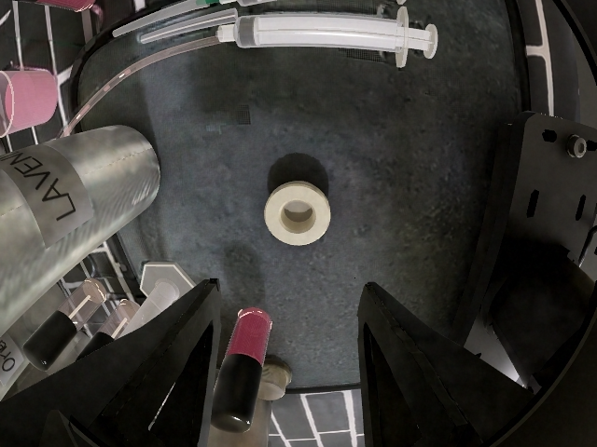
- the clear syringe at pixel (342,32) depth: 12.2 cm.
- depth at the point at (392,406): 7.6 cm.
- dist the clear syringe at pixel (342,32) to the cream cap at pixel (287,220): 10.2 cm.
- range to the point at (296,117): 15.7 cm.
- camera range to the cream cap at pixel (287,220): 16.8 cm.
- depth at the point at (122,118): 16.1 cm.
